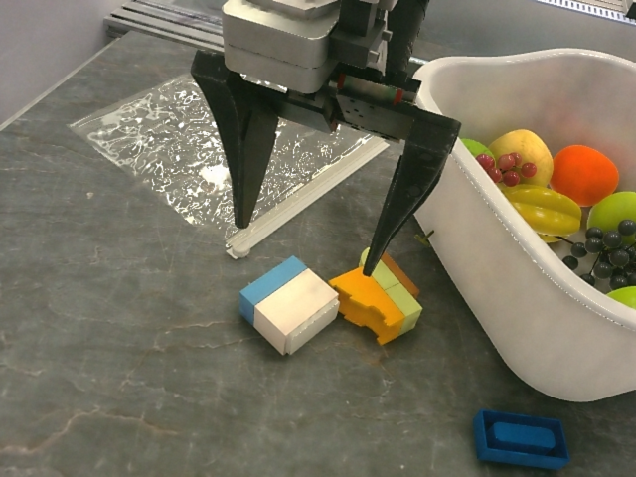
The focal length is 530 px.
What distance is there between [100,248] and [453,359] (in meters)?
0.343

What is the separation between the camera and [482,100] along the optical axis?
22.50 inches

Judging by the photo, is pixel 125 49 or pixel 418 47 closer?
pixel 125 49

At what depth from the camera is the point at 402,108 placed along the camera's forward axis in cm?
24.1

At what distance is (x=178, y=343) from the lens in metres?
0.445

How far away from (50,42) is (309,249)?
0.489 meters

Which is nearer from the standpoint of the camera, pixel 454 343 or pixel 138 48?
pixel 454 343

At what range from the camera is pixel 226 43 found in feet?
0.668

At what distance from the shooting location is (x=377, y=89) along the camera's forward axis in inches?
9.64

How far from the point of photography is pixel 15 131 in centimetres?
60.3

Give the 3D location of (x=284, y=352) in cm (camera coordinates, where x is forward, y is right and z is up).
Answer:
(44.5, -2.8, -9.6)

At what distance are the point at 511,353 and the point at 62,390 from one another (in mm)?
360

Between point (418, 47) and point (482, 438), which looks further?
point (418, 47)

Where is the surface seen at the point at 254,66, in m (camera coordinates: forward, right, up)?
(0.205, -0.024, 0.067)

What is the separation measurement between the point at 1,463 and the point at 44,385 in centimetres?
6.0

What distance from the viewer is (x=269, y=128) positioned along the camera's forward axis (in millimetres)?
336

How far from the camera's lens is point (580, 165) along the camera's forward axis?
1.846ft
